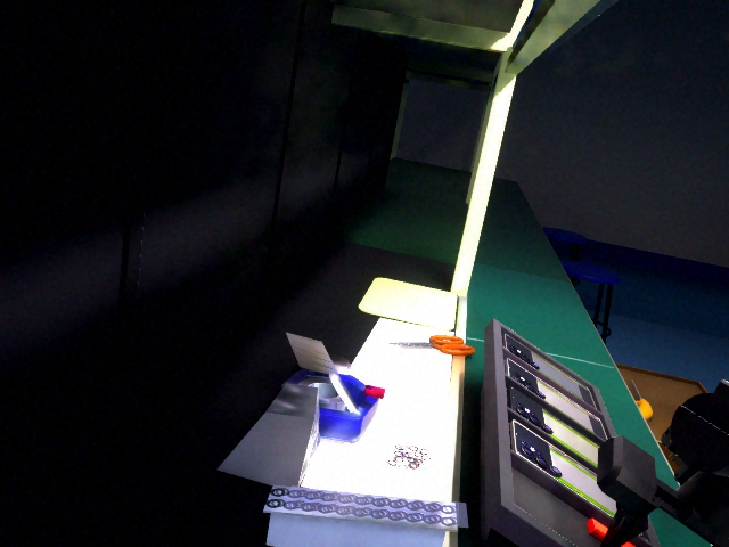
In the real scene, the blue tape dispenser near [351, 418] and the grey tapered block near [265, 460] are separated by 0.14 metres, point to point.
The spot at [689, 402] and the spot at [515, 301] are 1.12 metres apart.
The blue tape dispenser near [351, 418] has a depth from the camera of 0.81 metres.
